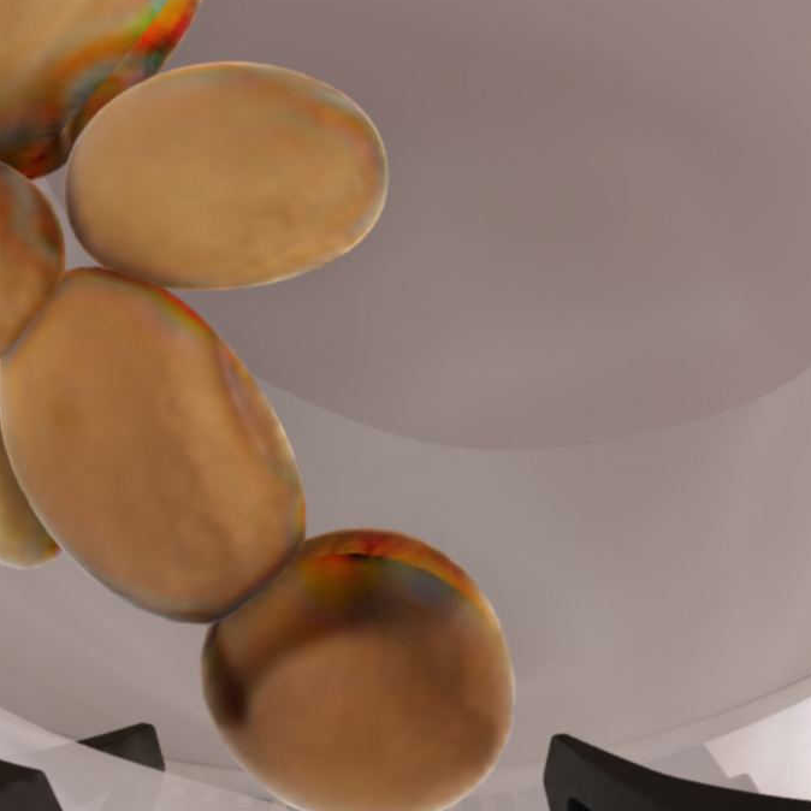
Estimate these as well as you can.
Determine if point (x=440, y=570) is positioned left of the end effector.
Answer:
no
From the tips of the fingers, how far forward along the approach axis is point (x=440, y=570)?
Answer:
9 millimeters
